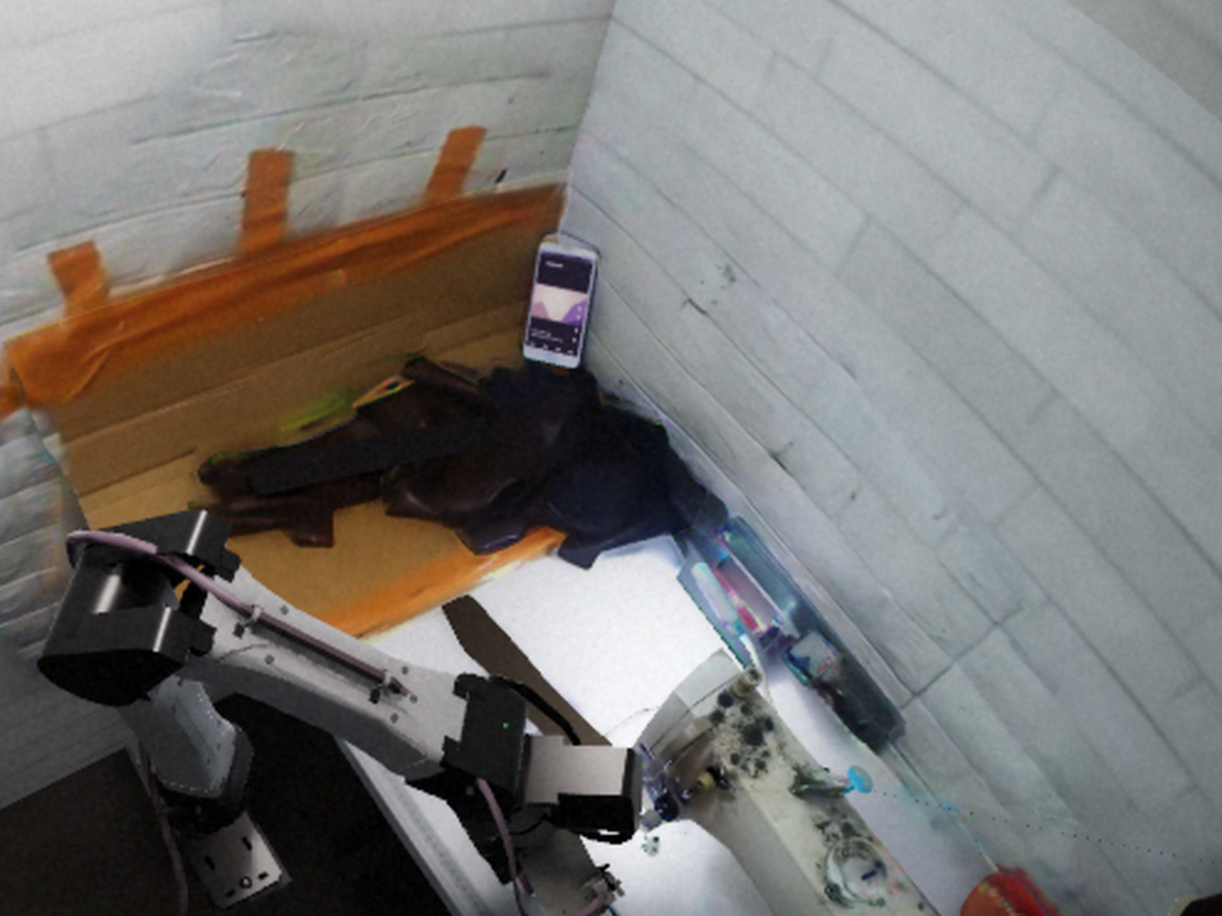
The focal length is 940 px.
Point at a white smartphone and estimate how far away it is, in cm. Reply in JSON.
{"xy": [566, 280], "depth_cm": 117.3}
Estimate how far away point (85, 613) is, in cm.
50.1
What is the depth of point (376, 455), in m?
1.073
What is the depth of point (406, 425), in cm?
110.9
